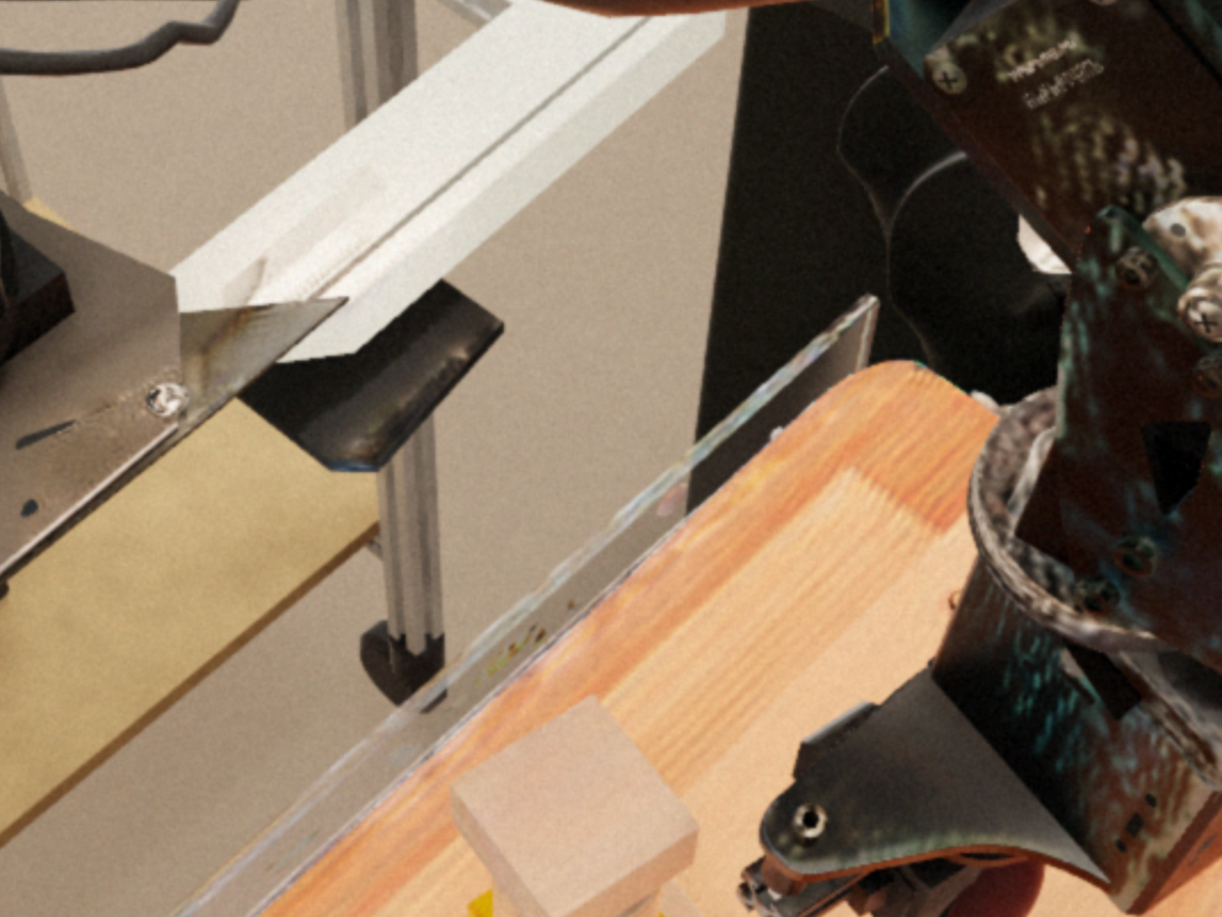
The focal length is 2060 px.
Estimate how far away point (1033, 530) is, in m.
0.256
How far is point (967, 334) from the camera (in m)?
0.703
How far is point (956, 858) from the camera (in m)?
0.297
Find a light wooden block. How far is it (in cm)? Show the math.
Pixel: (530, 820)
Endpoints: (515, 741), (634, 903)
Size in the image = √((634 - 515)² + (903 - 741)²) = 201 px
Actual size ≈ 3.2 cm
Depth = focal length × actual size / size in the image = 2060 × 3.2 / 201 = 32.8 cm
